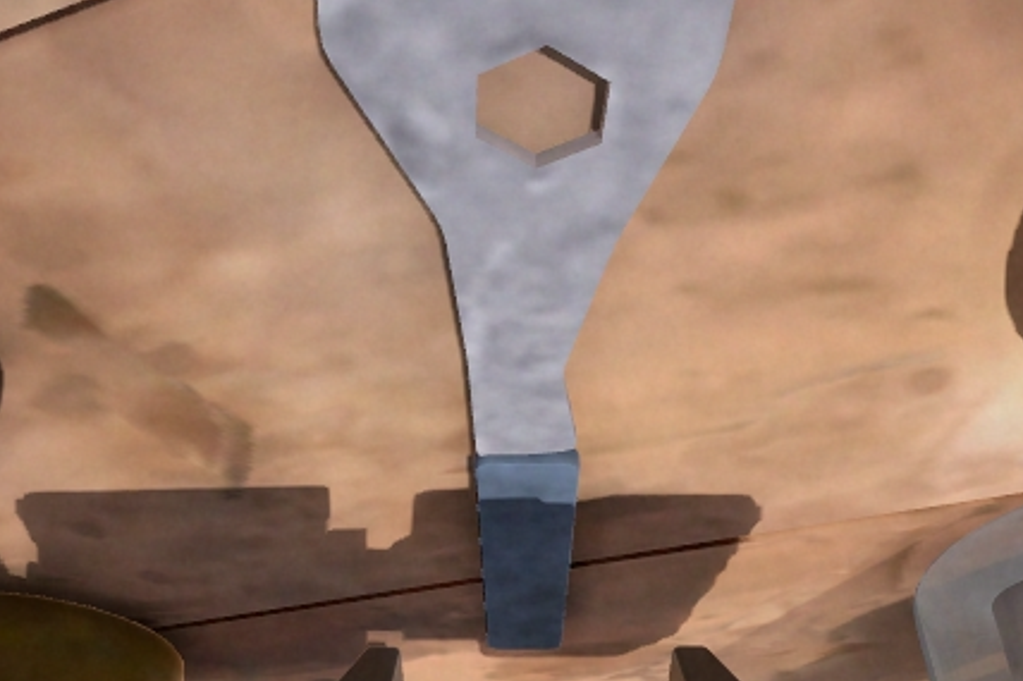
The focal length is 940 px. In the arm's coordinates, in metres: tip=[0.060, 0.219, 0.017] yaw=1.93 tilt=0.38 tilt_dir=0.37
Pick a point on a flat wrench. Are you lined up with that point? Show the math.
Flat wrench: pixel (402, 32)
Going straight down, the gripper lands at: (530, 377)
Gap right in the picture ≈ -0.014 m
Gap up in the picture ≈ 0.057 m
Picture right, in the arm's axes = (cos(yaw), sin(yaw)) = (cos(1.93), sin(1.93)) = (-0.352, 0.936)
Picture up, in the arm's axes = (-sin(yaw), cos(yaw)) = (-0.936, -0.352)
Move = gap right × picture right + gap up × picture up = -0.014 × (-0.352, 0.936) + 0.057 × (-0.936, -0.352) = (-0.048, -0.033) m
New position = tip + move = (0.060, 0.219) + (-0.048, -0.033) = (0.012, 0.186) m
Distance to move = √((-0.048)² + (-0.033)²) = 0.058 m
Lined up (within 0.02 m)? 0.058 ≥ 0.02, so no
